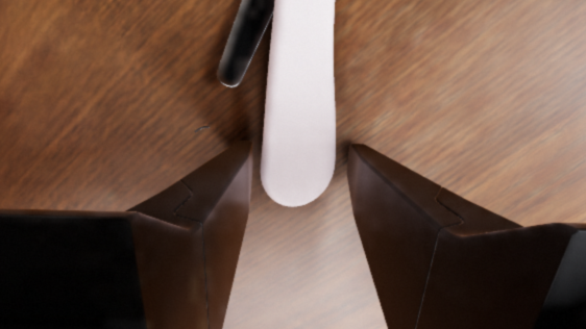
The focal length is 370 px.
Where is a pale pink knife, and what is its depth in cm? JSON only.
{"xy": [288, 181], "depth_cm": 10.6}
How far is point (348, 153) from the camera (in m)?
0.110
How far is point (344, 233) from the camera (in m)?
0.124
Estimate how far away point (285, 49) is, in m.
0.090
